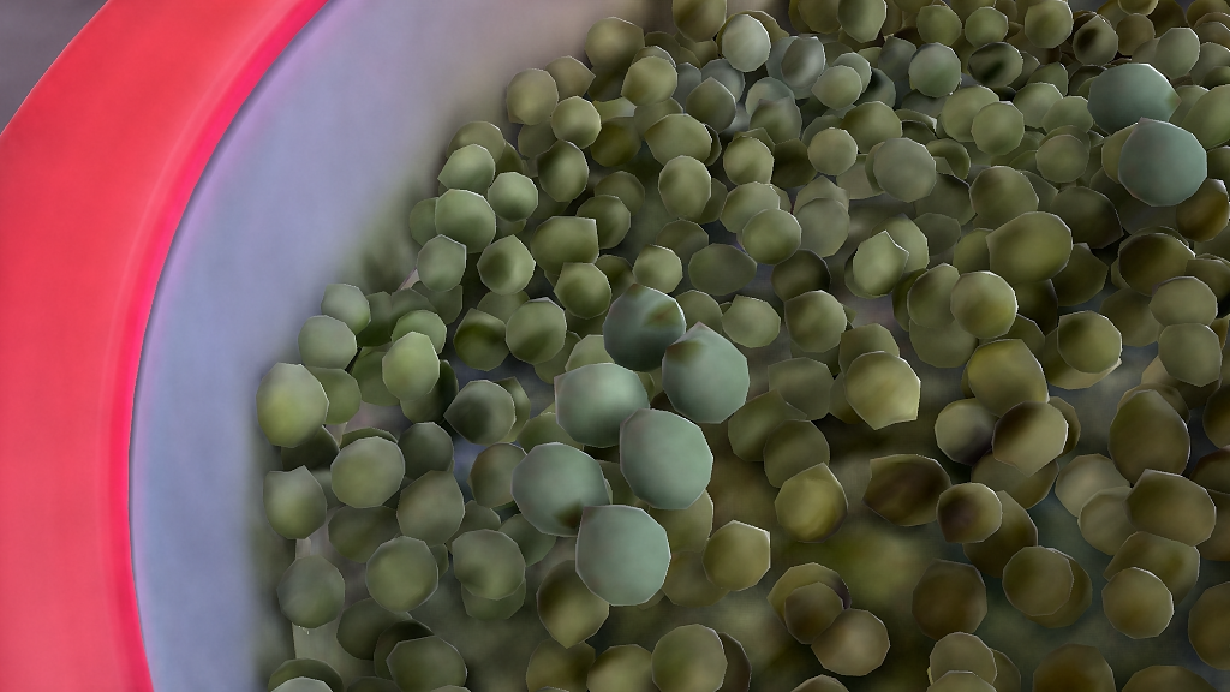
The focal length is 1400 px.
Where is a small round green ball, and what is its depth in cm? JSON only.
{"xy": [1170, 172], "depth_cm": 22.6}
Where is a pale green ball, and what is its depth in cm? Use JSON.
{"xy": [605, 397], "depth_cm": 21.2}
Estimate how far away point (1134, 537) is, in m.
0.20
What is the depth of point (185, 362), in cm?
22.1
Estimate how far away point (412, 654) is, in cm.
21.5
